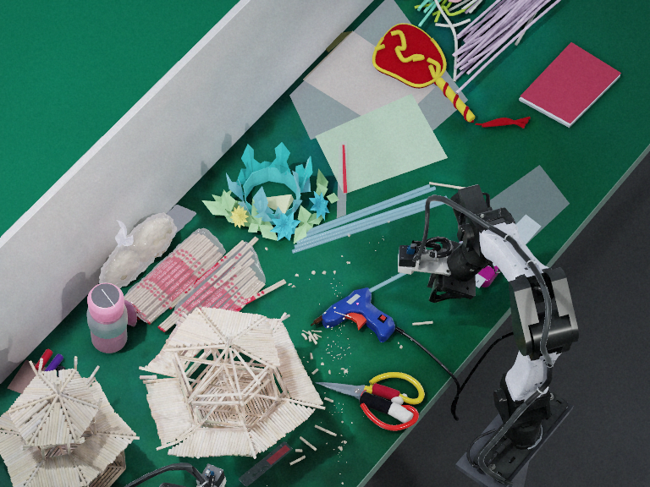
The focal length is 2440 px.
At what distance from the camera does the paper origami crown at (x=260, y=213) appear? About 446 centimetres
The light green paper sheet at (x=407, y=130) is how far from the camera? About 462 centimetres
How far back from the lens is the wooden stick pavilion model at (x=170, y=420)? About 414 centimetres
